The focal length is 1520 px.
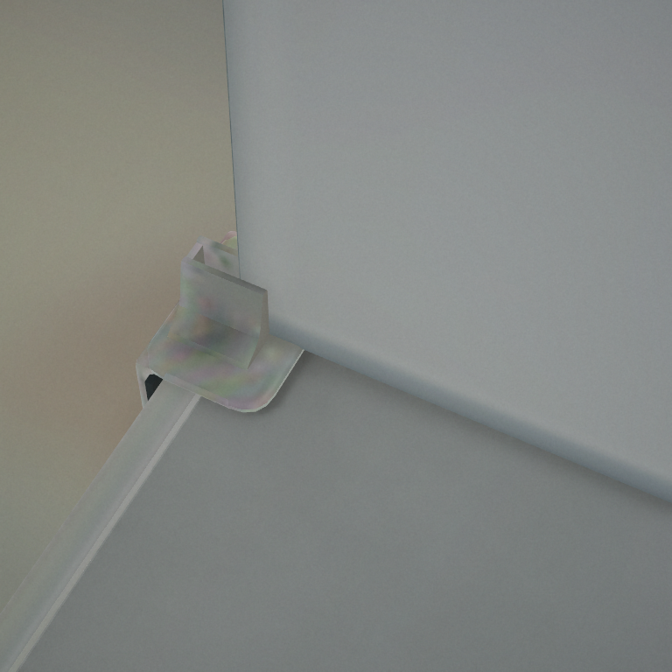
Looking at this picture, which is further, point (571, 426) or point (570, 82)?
point (571, 426)

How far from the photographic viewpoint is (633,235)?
0.32 metres

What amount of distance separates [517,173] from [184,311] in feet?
0.41

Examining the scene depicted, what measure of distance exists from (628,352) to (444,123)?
0.07 m

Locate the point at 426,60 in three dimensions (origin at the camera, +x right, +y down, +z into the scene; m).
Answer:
(0.018, -0.055, 0.305)

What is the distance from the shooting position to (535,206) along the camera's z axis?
32.3cm

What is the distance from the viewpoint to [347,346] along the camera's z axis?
0.40 meters

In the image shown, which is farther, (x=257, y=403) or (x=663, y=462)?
(x=257, y=403)

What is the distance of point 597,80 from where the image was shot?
0.29 m

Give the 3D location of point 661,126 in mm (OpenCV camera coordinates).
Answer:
(62, -40, 289)

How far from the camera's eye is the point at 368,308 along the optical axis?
0.38 meters

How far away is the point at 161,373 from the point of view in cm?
40.4

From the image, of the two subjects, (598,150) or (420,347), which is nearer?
(598,150)

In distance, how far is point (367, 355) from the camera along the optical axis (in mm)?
397

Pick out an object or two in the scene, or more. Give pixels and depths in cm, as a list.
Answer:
- shelf clip (241, 367): 40.5 cm

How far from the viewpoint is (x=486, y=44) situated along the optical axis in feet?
0.97

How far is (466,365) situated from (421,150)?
2.84 inches
